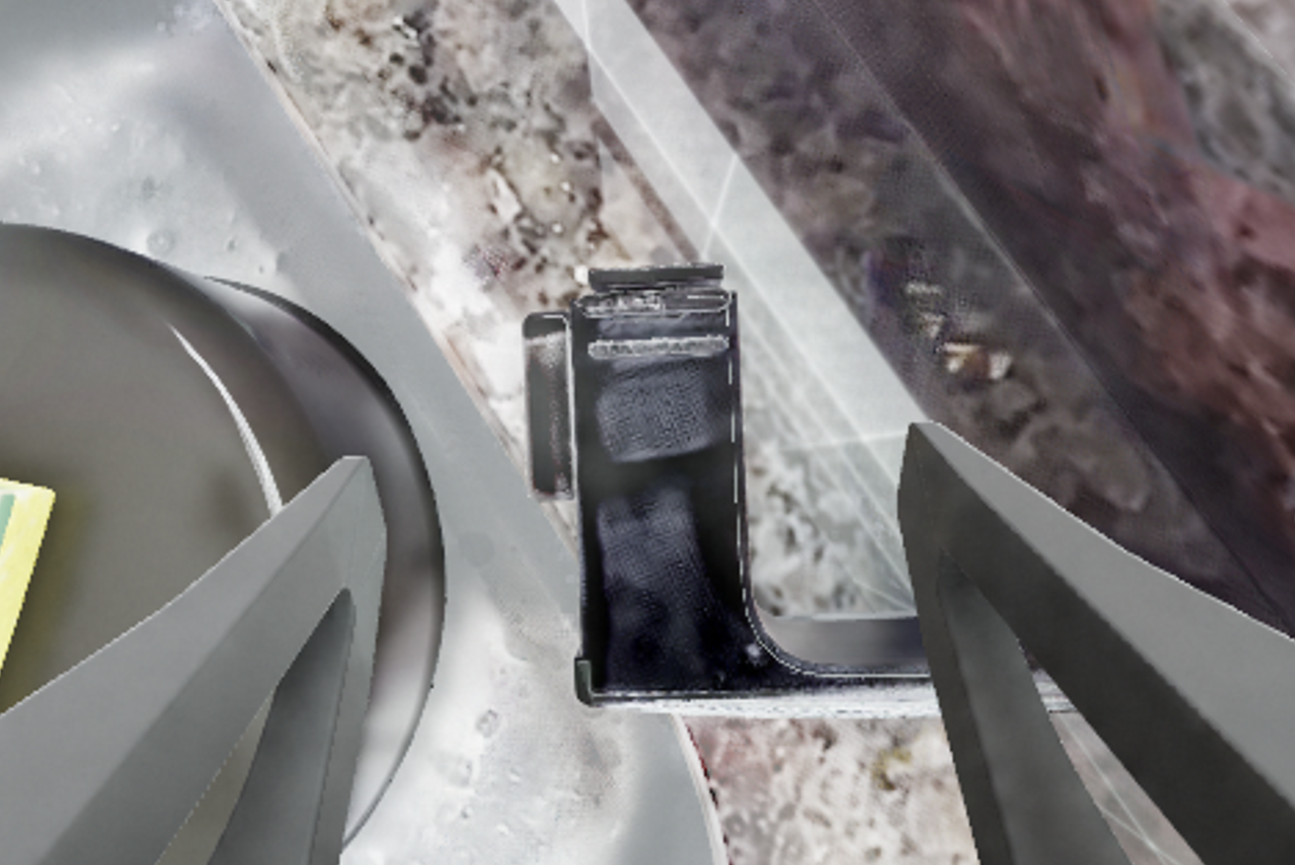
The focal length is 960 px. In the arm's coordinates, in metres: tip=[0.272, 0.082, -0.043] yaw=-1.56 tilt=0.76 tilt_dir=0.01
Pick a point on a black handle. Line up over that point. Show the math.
Black handle: pixel (592, 393)
Where the gripper would land: (637, 477)
Error right in the image ≈ -0.007 m
Error up in the image ≈ 0.013 m
Image right, in the arm's axes = (cos(yaw), sin(yaw)) = (cos(-1.56), sin(-1.56)) = (0.011, -1.000)
Image up, in the arm's axes = (-sin(yaw), cos(yaw)) = (1.000, 0.011)
Move = error right * image right + error up * image up = -0.007 * (0.011, -1.000) + 0.013 * (1.000, 0.011) = (0.013, 0.007) m
Goal = tip + move = (0.272, 0.082) + (0.013, 0.007) = (0.285, 0.089) m
Distance to move = sqrt(0.013^2 + 0.007^2) = 0.015 m
Lined up before the move (within 0.02 m)? 0.015 < 0.02, so yes
